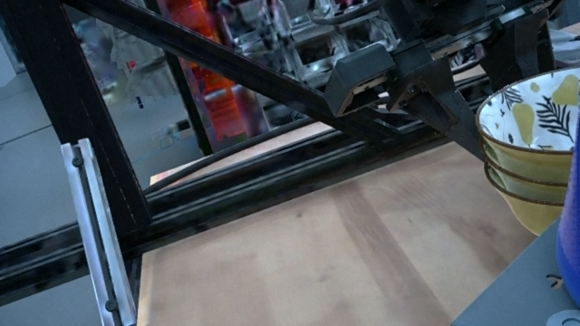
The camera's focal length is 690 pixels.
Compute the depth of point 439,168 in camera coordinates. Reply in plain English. Looks like 539 mm.
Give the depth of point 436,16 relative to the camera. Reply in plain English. It's roughly 428 mm from the lens.
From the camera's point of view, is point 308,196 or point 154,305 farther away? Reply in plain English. point 308,196
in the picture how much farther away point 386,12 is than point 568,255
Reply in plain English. My estimate is 317 mm.
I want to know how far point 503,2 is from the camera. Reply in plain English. I'd estimate 466 mm.
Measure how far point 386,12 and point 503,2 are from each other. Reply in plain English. Close to 80 mm.
